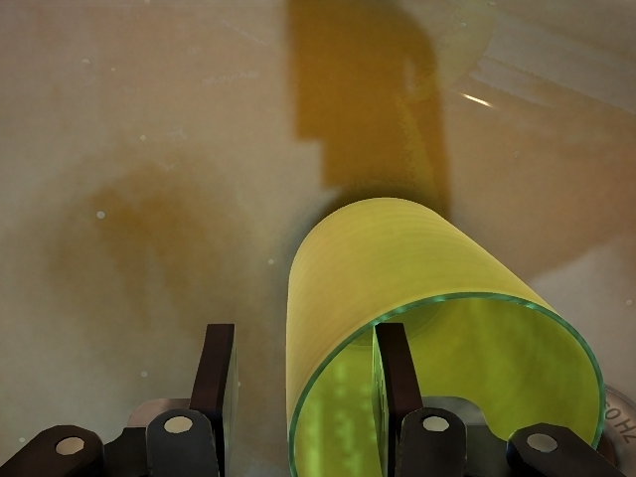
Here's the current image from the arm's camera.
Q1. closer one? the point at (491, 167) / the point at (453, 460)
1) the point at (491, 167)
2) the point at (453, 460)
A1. 2

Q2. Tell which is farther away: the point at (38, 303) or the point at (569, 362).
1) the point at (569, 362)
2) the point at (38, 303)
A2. 2

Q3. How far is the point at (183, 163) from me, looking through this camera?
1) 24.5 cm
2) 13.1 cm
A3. 1

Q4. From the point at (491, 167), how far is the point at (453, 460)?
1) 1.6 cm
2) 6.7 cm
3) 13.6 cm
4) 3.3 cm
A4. 3

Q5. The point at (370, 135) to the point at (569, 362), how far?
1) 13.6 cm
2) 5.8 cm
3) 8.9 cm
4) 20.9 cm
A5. 3

